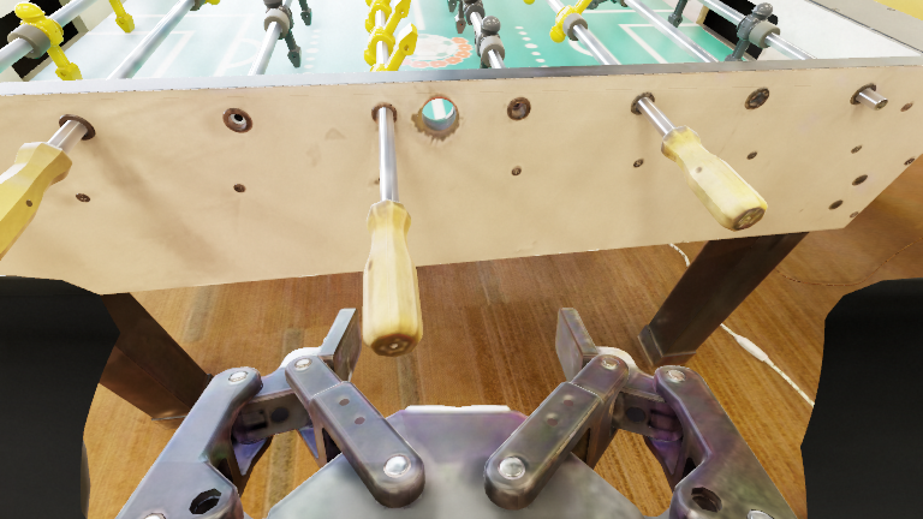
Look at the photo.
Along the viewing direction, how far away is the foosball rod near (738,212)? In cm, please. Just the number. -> 33.4
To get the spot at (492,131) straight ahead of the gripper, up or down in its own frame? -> up
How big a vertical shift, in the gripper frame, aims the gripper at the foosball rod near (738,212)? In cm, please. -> up 0.6
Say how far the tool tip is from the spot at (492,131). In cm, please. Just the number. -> 33.2
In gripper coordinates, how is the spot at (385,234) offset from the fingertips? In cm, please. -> left 5.5, up 0.0, forward 11.4
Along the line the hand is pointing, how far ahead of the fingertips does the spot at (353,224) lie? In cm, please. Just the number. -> 35.7
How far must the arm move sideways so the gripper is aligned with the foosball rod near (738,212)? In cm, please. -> right 23.2
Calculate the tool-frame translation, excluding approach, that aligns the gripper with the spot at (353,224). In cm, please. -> left 14.5, down 6.4
